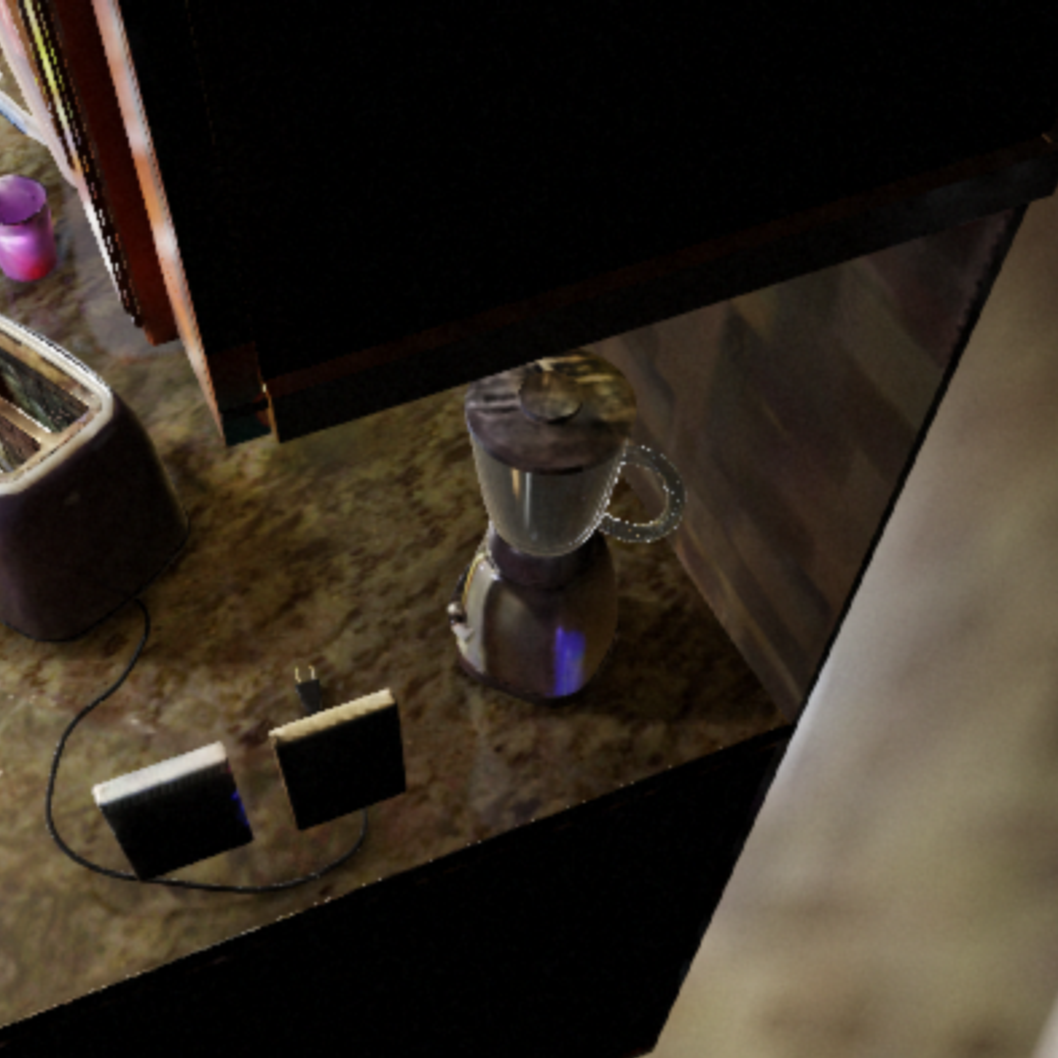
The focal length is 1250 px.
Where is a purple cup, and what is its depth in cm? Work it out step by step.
Pixel: (20, 240)
Endpoints: (4, 177), (20, 281)
Span in pixels = √((20 − 4)² + (281 − 177)²) = 105 px
True span ≈ 10.6 cm
Distance from the camera = focal length × true span / span in pixels = 1250 × 10.6 / 105 = 126.2 cm
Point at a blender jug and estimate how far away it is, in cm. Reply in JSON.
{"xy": [559, 487], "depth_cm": 78.2}
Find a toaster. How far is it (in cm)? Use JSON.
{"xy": [28, 449], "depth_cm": 99.2}
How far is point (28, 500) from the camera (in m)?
0.923
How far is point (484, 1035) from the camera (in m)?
1.367
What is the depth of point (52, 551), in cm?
96.7
